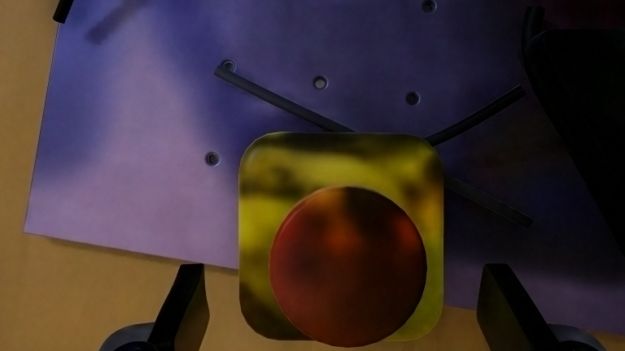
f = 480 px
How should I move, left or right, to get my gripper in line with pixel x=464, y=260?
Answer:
The answer is right.
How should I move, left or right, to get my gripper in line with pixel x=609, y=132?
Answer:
The answer is right.
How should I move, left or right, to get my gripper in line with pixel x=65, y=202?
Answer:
The answer is left.
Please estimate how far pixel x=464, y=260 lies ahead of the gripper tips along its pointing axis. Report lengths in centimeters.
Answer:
That'd be 4.0 centimeters.
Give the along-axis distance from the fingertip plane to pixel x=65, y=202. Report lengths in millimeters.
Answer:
I'd say 48 millimeters.
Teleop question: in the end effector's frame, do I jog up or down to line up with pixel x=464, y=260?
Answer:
Go down.
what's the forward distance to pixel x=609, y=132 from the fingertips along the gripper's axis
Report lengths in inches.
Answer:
Estimated 1.5 inches.
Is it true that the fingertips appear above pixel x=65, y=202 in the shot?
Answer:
No.
